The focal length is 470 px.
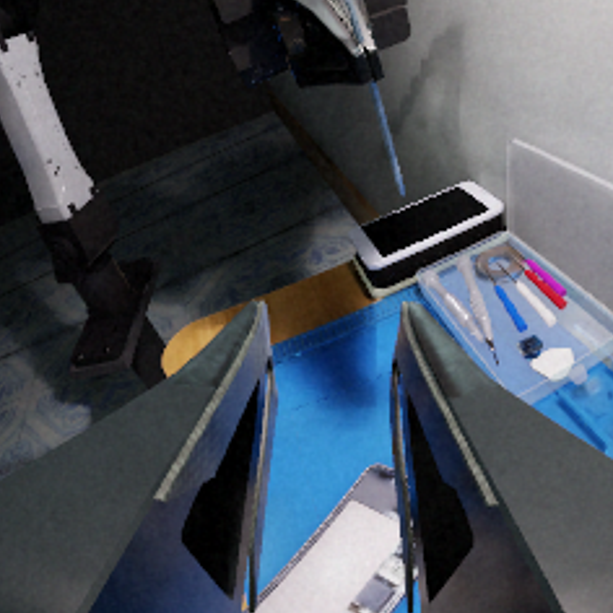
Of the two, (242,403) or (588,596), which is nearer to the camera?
(588,596)

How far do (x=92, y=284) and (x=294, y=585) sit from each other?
394 mm

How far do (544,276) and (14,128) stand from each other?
0.528 m

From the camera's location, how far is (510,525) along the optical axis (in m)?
0.039

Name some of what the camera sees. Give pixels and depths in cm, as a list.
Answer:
- white phone (398, 240): 44.2 cm
- clear plastic tool box (606, 297): 31.6 cm

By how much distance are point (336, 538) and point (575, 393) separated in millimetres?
189

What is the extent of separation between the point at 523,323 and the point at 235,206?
1.591 metres

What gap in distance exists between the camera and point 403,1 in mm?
209

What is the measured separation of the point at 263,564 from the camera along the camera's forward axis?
0.288 metres

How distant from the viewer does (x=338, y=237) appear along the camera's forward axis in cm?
137.8

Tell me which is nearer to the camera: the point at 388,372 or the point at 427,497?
the point at 427,497

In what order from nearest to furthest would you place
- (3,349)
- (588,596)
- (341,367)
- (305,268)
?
(588,596) < (341,367) < (305,268) < (3,349)

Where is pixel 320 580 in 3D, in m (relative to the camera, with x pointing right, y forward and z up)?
(0.005, 0.267, -0.176)

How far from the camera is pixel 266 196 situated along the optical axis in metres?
1.783

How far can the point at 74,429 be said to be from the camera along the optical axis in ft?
3.700

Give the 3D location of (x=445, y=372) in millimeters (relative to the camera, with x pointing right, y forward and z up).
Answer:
(20, 68, -11)

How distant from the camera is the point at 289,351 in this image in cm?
43.9

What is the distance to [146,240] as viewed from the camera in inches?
73.73
